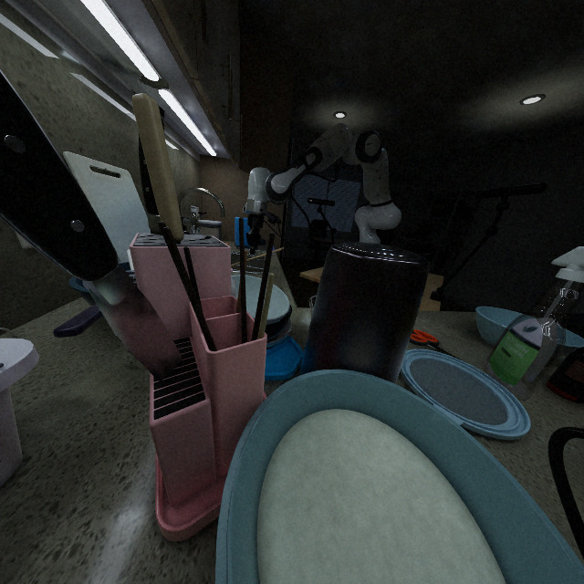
Given the clear spray bottle at (517, 358) and the black handled utensil at (44, 198), the farther one from the lens is the clear spray bottle.
From the lens, the spot at (193, 167) is about 135 centimeters away.
Taking depth into account, the spot at (269, 508) and the black handled utensil at (44, 198) are 23 centimeters apart.
Between the spot at (299, 50) and the spot at (259, 364), the lens is nearest to the spot at (259, 364).
The spot at (3, 128) lies at roughly 6 centimeters from the camera.
